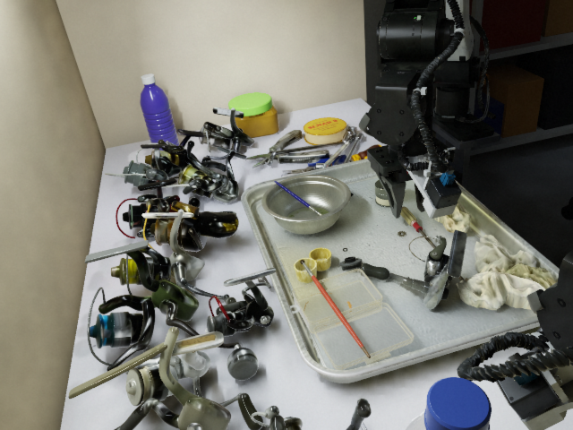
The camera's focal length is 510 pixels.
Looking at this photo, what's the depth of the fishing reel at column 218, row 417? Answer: Looks like 47.1 cm.
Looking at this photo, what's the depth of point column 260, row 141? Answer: Looks like 107.6 cm.
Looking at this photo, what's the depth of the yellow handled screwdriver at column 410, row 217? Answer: Looks like 74.4 cm.
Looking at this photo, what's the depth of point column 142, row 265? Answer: Looks like 58.1 cm.
